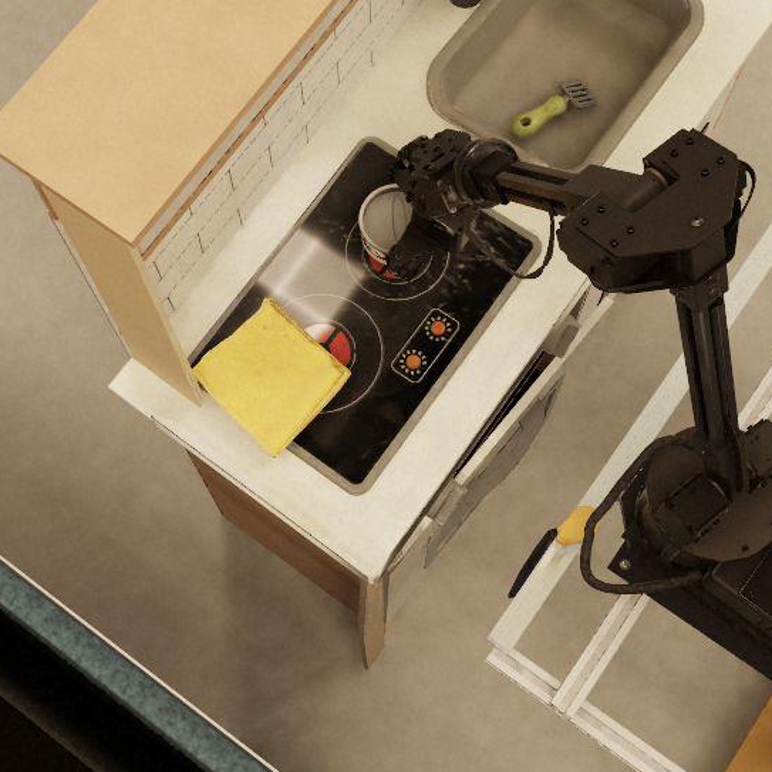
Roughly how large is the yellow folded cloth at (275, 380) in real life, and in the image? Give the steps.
Physical size ≈ 10.1 cm
Opposite edges: (228, 337), (314, 417)
Apparent size = √((314 − 228)² + (417 − 337)²) = 117 px
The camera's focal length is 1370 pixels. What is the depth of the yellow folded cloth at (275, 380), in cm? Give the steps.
Depth = focal length × physical size ÷ apparent size = 1370 × 10.1 ÷ 117 = 118.3 cm
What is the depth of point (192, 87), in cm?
77.8
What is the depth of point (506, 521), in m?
1.803
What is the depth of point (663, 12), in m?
1.314
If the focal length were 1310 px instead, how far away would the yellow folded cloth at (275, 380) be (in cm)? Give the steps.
Depth = focal length × physical size ÷ apparent size = 1310 × 10.1 ÷ 117 = 113.1 cm
